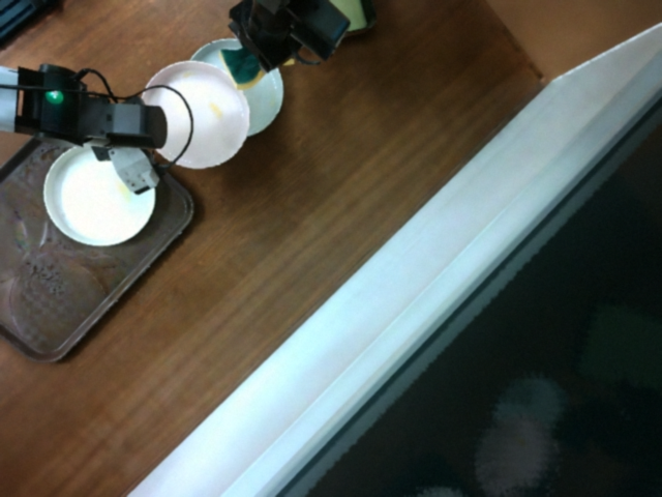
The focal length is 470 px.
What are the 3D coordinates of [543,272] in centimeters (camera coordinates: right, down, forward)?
(22.8, 2.6, 50.7)

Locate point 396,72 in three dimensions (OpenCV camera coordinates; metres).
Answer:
(0.135, -0.360, 0.970)

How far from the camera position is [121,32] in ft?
2.854

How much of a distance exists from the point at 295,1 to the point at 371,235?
0.494m

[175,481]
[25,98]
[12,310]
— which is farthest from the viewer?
[12,310]

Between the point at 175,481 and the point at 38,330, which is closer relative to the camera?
the point at 175,481

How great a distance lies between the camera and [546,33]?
0.953 metres

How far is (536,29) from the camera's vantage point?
3.163ft

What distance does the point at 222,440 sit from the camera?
0.728m

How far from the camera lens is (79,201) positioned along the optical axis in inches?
33.67

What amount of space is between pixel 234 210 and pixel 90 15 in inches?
17.13

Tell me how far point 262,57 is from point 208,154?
0.217 meters

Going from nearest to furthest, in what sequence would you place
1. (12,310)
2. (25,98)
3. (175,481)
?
(25,98)
(175,481)
(12,310)

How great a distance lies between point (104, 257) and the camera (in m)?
0.868

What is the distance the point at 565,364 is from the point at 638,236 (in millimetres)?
155

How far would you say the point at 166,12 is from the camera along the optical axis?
2.900 ft

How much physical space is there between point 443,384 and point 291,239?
0.520 meters

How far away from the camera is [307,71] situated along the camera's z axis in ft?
3.070

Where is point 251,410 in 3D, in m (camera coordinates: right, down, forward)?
(-0.124, 0.254, 0.741)

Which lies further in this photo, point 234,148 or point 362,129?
point 362,129

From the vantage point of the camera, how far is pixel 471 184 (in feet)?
2.781

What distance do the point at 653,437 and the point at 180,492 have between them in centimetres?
62.4

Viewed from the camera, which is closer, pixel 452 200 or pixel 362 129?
pixel 452 200
